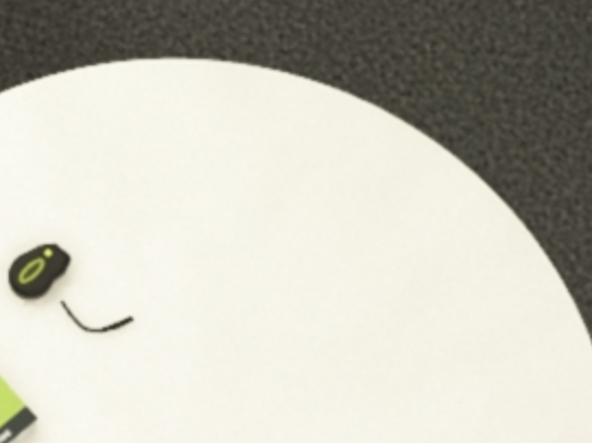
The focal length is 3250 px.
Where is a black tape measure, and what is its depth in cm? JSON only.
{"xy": [25, 278], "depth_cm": 447.6}
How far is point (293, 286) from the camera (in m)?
4.50
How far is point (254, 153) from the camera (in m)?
4.55
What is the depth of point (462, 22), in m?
5.41
